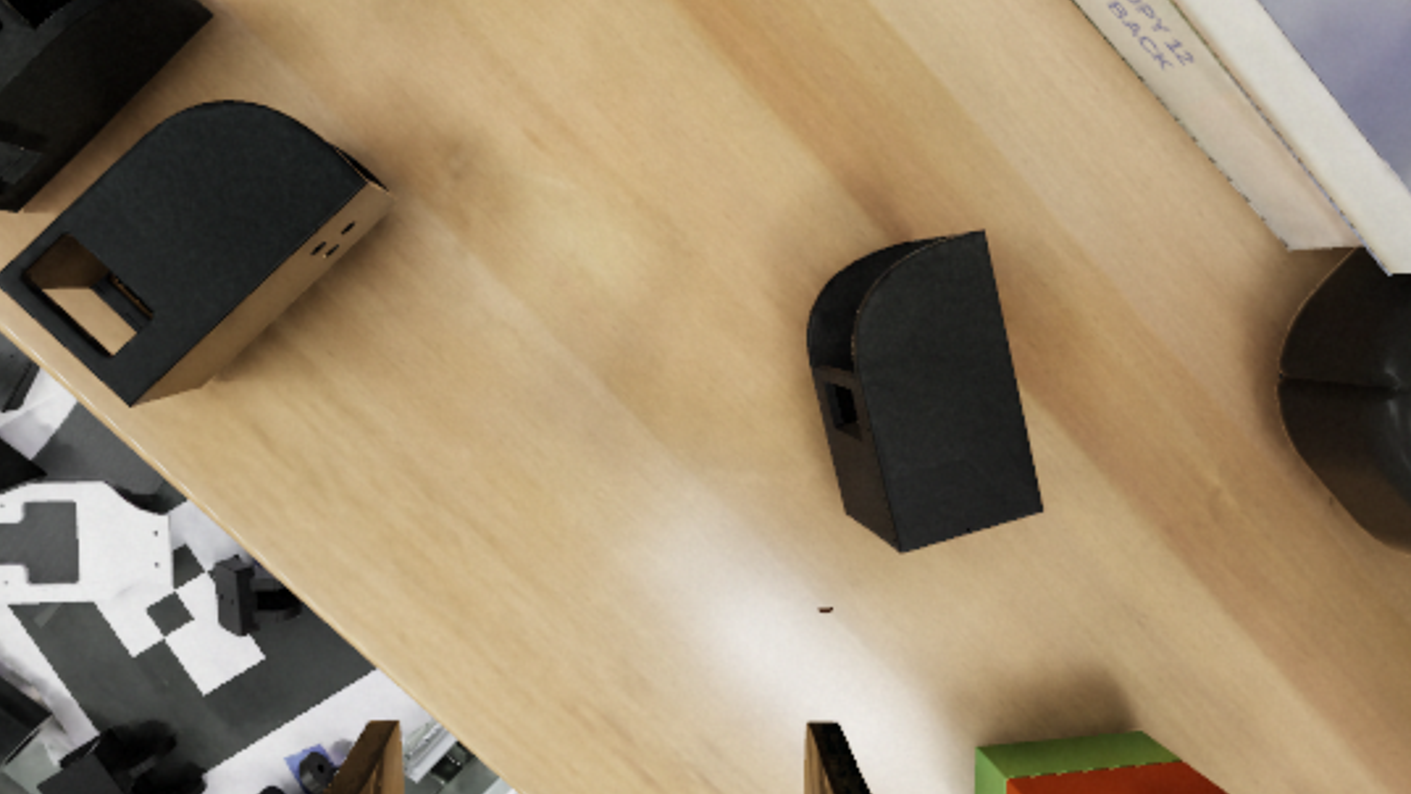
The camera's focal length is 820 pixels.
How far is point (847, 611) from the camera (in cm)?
27.5
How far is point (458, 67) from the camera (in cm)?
24.8
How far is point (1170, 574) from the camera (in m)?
0.287
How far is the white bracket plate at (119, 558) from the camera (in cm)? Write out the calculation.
Real size ≈ 7.0 cm
Opposite edges: (50, 481), (53, 601)
Apparent size = √((53 − 50)² + (601 − 481)²) = 120 px
Depth = focal length × real size / apparent size = 820 × 7.0 / 120 = 47.8 cm
